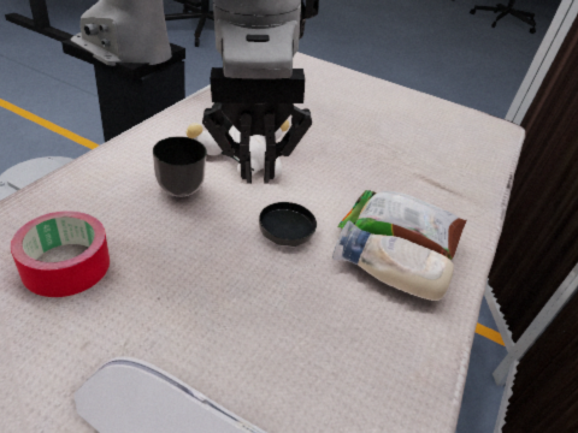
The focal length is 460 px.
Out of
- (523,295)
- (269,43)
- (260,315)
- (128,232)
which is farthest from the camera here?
(523,295)

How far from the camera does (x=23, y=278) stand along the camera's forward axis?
50.9 cm

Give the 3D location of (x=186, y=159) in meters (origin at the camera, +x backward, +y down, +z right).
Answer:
(-0.703, -0.088, -0.158)

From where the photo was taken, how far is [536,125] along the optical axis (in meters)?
1.328

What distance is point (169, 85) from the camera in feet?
3.431

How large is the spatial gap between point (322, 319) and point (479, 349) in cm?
109.6

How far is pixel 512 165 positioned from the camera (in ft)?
2.919

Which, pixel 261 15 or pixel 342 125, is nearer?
pixel 261 15

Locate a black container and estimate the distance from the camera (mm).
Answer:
[288, 217], 669 mm

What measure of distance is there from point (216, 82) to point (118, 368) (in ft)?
0.929

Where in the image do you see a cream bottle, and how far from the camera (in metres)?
(422, 265), 0.565 metres

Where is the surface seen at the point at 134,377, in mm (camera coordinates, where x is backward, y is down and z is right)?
(-420, 148, -142)

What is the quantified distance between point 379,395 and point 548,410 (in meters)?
0.610

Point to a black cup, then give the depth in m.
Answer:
(172,175), 0.638 m

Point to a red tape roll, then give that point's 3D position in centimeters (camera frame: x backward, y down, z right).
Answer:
(33,272), at (-49.1, 6.0, -27.6)

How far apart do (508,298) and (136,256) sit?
1167 mm

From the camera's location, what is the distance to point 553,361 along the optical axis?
0.995 metres

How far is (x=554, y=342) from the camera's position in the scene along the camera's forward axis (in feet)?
3.471

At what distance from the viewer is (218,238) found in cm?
62.5

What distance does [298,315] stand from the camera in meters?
0.544

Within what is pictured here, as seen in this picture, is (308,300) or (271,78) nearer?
(271,78)
